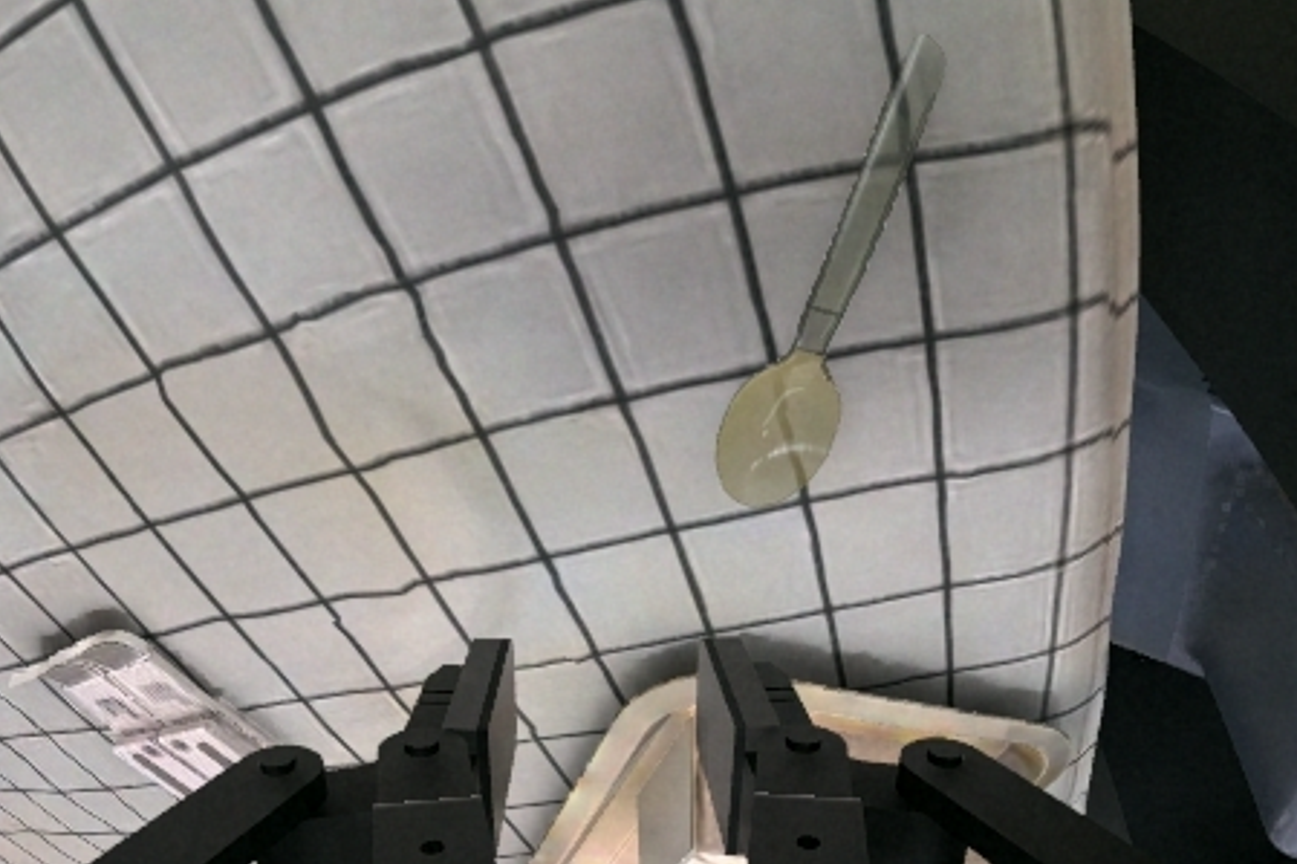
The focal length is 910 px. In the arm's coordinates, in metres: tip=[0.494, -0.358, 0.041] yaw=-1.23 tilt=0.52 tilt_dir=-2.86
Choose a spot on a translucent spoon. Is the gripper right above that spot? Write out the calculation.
Translucent spoon: at (769, 458)
Going straight down, the gripper lands at: (613, 386)
Gap right in the image ≈ 0.040 m
Gap up in the image ≈ -0.018 m
Image right, in the arm's axes = (cos(yaw), sin(yaw)) = (cos(-1.23), sin(-1.23)) = (0.334, -0.942)
Image up, in the arm's axes = (-sin(yaw), cos(yaw)) = (0.942, 0.334)
Move = gap right × image right + gap up × image up = 0.040 × (0.334, -0.942) + (-0.018) × (0.942, 0.334) = (-0.004, -0.044) m
Target = tip + move = (0.494, -0.358) + (-0.004, -0.044) = (0.490, -0.402) m
Distance to move = √((-0.004)² + (-0.044)²) = 0.044 m
Lined up (within 0.02 m)? 0.044 ≥ 0.02, so no
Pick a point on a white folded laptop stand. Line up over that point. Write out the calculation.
White folded laptop stand: at (122, 663)
Going straight down, the gripper lands at: (613, 386)
Gap right in the image ≈ -0.178 m
Gap up in the image ≈ -0.117 m
Image right, in the arm's axes = (cos(yaw), sin(yaw)) = (cos(-1.23), sin(-1.23)) = (0.334, -0.942)
Image up, in the arm's axes = (-sin(yaw), cos(yaw)) = (0.942, 0.334)
Move = gap right × image right + gap up × image up = -0.178 × (0.334, -0.942) + (-0.117) × (0.942, 0.334) = (-0.170, 0.129) m
Target = tip + move = (0.494, -0.358) + (-0.170, 0.129) = (0.324, -0.229) m
Distance to move = √((-0.170)² + 0.129²) = 0.213 m
Lined up already (within 0.02 m)? 0.213 ≥ 0.02, so no
